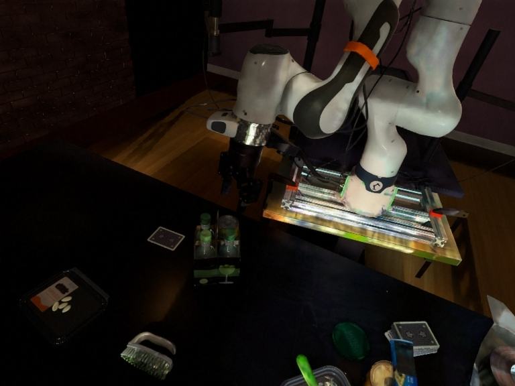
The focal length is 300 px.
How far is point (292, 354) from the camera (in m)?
0.67
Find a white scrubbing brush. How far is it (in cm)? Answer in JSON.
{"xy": [163, 361], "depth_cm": 59.4}
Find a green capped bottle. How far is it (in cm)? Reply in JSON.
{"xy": [224, 250], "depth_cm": 73.2}
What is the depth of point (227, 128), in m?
0.60
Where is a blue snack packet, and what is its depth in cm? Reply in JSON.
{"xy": [408, 377], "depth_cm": 58.5}
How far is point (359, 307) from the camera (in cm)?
78.1
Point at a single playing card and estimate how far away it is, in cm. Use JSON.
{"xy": [162, 237], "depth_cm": 88.7}
